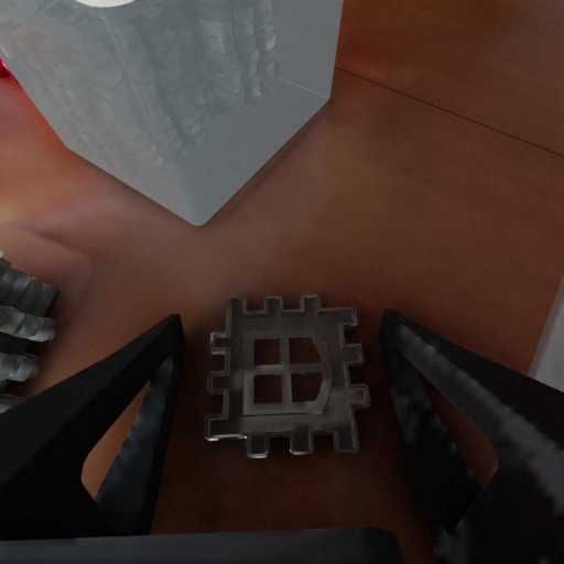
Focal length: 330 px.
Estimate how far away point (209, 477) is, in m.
0.104
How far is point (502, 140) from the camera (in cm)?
17.5
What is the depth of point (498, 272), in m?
0.137
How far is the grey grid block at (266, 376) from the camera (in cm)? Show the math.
Physical size: about 4.9 cm
Edge pixels: (207, 379), (350, 373)
Apparent size = sqrt((350 - 207)^2 + (379 - 373)^2) = 143 px
Depth = focal length * physical size / apparent size = 330 * 4.9 / 143 = 11.3 cm
